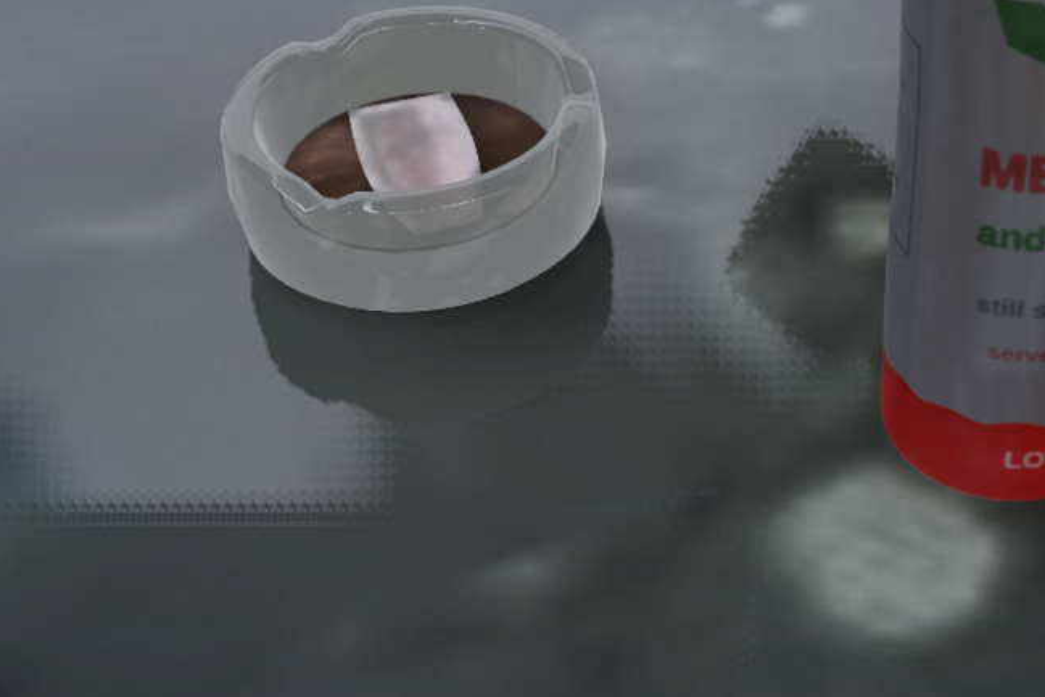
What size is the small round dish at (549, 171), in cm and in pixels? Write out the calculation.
Real size ≈ 10.2 cm
Opposite edges: (228, 190), (603, 127)
Size in pixels = sqrt((603 - 228)^2 + (190 - 127)^2) = 380 px
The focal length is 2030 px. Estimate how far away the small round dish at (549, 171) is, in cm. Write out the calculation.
Depth = focal length * real size / size in pixels = 2030 * 10.2 / 380 = 54.5 cm
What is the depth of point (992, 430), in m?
0.455
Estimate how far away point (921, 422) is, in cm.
46.6
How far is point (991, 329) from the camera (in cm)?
43.6
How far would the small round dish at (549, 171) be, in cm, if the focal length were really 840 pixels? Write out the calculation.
Depth = focal length * real size / size in pixels = 840 * 10.2 / 380 = 22.5 cm
